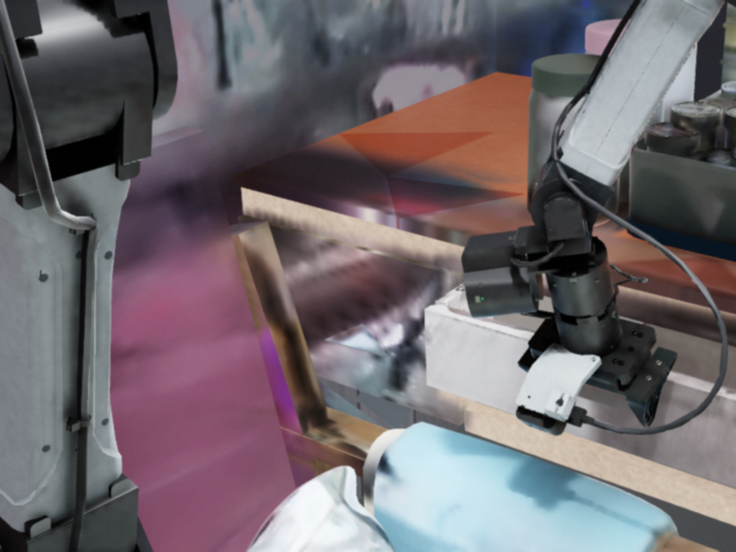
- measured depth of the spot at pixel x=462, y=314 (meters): 1.352
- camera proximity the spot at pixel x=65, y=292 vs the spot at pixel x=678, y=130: spot at pixel x=65, y=292
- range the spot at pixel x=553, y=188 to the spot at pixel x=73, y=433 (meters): 0.564
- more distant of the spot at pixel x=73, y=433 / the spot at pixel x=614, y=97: spot at pixel x=614, y=97
